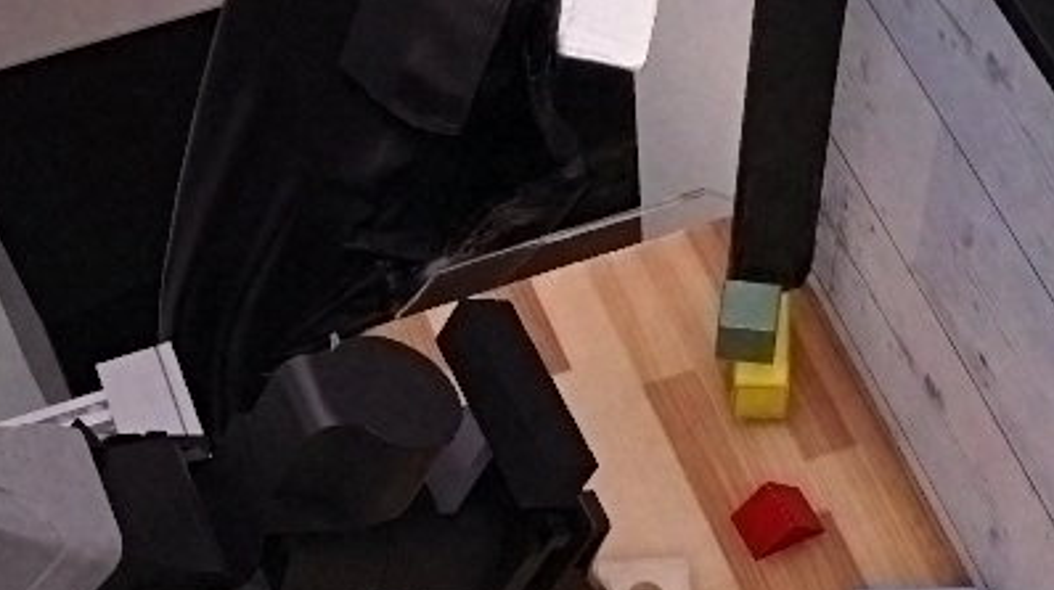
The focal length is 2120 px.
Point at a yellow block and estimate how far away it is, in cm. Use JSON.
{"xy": [761, 382], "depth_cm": 107.2}
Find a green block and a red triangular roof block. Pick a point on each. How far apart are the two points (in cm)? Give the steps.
Green block: pixel (737, 339), depth ≈ 106.1 cm
Red triangular roof block: pixel (771, 504), depth ≈ 105.0 cm
Offset across the image ≈ 8.4 cm
Depth offset = 106.1 - 105.0 = 1.1 cm
Total distance = sqrt(offset across the image^2 + depth offset^2) = sqrt(8.4^2 + 1.1^2) = 8.5 cm
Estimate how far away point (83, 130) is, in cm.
127.0
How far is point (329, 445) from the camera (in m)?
0.794
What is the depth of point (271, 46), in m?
1.262
